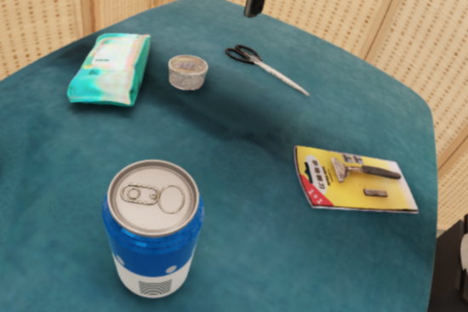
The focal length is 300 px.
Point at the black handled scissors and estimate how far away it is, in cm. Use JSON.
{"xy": [249, 59], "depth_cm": 51.7}
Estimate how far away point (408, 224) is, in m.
0.333
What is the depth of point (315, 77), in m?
0.523
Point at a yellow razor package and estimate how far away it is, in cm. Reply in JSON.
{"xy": [340, 191], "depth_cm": 34.9}
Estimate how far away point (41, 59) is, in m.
0.468
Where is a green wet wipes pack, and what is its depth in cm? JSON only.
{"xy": [99, 73], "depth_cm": 38.3}
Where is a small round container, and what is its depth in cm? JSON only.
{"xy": [188, 86], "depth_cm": 43.5}
